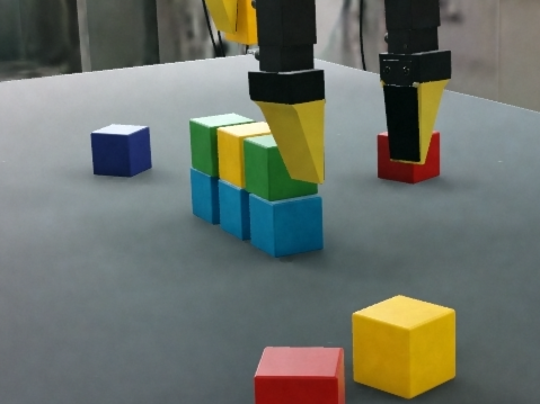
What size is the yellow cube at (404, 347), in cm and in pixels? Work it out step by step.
Physical span ≈ 4.1 cm
Opposite edges: (353, 347), (455, 347)
Apparent span = 455 - 353 = 102 px
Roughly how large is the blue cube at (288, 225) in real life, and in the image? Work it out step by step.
Physical span ≈ 4.1 cm
Opposite edges: (250, 225), (322, 225)
Apparent span = 322 - 250 = 72 px
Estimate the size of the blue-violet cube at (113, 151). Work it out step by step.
Physical span ≈ 4.0 cm
Opposite edges: (92, 153), (150, 149)
Apparent span = √((150 - 92)² + (153 - 149)²) = 58 px
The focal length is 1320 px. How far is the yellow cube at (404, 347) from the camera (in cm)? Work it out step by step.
Depth = focal length × physical span / apparent span = 1320 × 4.1 / 102 = 53.1 cm
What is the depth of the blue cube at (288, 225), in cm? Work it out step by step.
Depth = focal length × physical span / apparent span = 1320 × 4.1 / 72 = 75.2 cm
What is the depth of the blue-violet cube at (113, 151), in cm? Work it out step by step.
Depth = focal length × physical span / apparent span = 1320 × 4.0 / 58 = 91.0 cm
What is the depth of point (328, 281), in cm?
66.6
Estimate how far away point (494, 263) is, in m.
0.686
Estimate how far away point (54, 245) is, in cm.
74.3
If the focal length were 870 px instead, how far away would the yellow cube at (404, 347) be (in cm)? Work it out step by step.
Depth = focal length × physical span / apparent span = 870 × 4.1 / 102 = 35.0 cm
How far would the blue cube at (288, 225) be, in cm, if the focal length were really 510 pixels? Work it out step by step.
Depth = focal length × physical span / apparent span = 510 × 4.1 / 72 = 29.0 cm
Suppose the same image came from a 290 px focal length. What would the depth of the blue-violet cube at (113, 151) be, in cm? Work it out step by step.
Depth = focal length × physical span / apparent span = 290 × 4.0 / 58 = 20.0 cm
